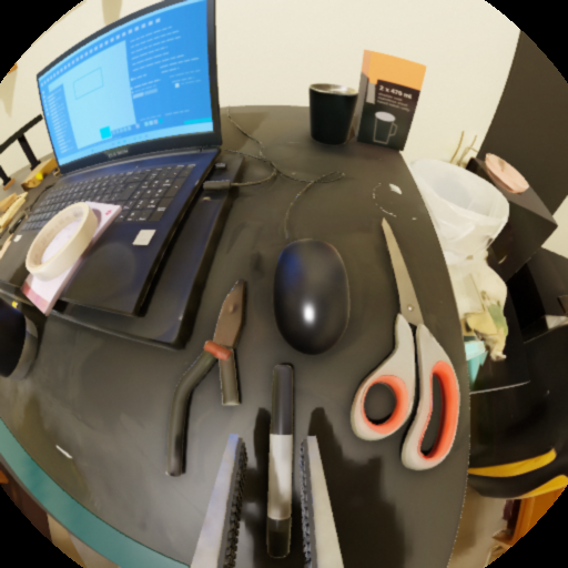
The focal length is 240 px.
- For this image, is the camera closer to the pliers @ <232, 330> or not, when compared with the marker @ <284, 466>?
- No
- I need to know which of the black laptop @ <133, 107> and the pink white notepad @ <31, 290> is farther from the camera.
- That's the black laptop.
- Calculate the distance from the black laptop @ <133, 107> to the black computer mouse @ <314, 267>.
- Looks like 33.3 centimetres.
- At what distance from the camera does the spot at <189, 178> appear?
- About 23.6 centimetres from the camera.
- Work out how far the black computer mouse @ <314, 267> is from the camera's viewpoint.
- Estimated at 16.7 centimetres.
